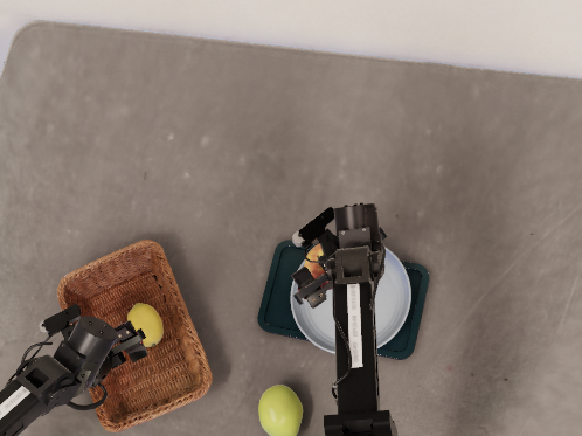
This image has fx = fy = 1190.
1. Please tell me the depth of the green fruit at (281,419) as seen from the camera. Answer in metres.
1.87
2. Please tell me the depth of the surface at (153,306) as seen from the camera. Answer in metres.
2.03
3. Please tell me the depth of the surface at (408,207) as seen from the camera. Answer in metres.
2.01
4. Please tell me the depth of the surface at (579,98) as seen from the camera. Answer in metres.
2.01
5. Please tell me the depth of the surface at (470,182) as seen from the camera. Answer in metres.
2.00
